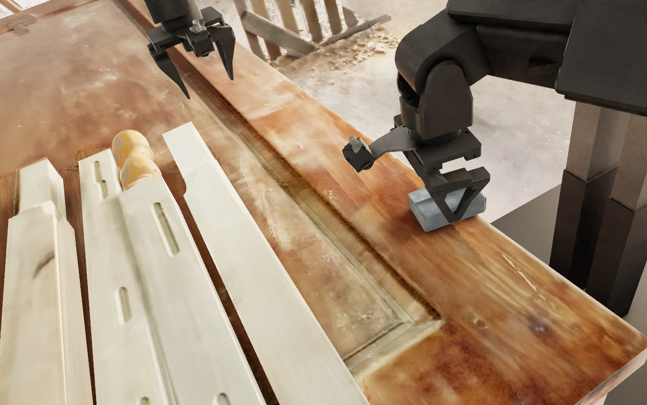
Question: How do the spot at pixel (221, 226) and the pale furniture leg at pixel (215, 363) compare, which is closer to the camera?
Answer: the pale furniture leg at pixel (215, 363)

Question: Depth reading at the spot at pixel (136, 135)?
Answer: About 86.5 cm.

Question: Quick one: the spot at pixel (78, 333) nearer the lens than the spot at pixel (83, 195)?
Answer: yep

Question: How long would a straight line from the pale furniture leg at pixel (215, 363) to the spot at pixel (83, 195) be?
Answer: Best guess: 42.1 cm.

Question: So how far away from us is the spot at pixel (241, 270) in this picture?
Answer: The depth is 54.7 cm.

Question: Compute the depth of the spot at pixel (226, 280) in camera coordinates.
Answer: Looks like 54.0 cm.

Question: At what distance from the camera does the spot at pixel (45, 316) appear?
Answer: It's about 56.2 cm away.

